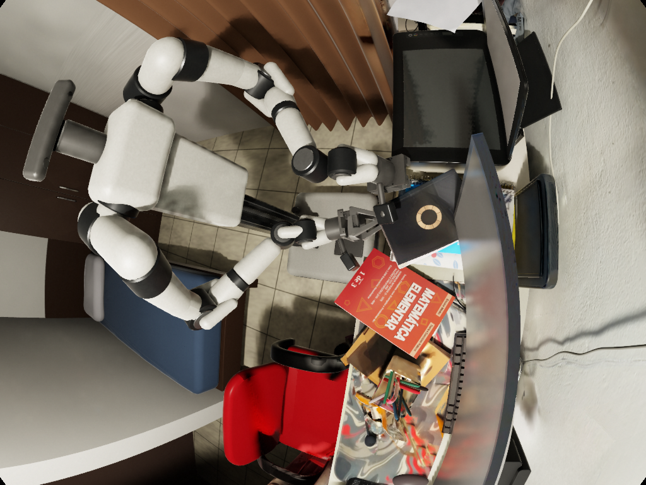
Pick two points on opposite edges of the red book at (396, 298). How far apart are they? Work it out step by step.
Physical size ~ 17.6 cm
Edges: (374, 331), (414, 272)
Size in the image = sqrt((414 - 374)**2 + (331 - 272)**2) = 71 px
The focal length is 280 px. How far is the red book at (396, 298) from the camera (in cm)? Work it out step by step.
Depth = focal length * physical size / size in the image = 280 * 17.6 / 71 = 69.4 cm
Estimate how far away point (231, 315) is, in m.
1.539
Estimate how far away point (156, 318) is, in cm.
149.4
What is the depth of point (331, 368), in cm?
87.6
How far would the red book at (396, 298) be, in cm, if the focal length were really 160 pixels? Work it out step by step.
Depth = focal length * physical size / size in the image = 160 * 17.6 / 71 = 39.7 cm
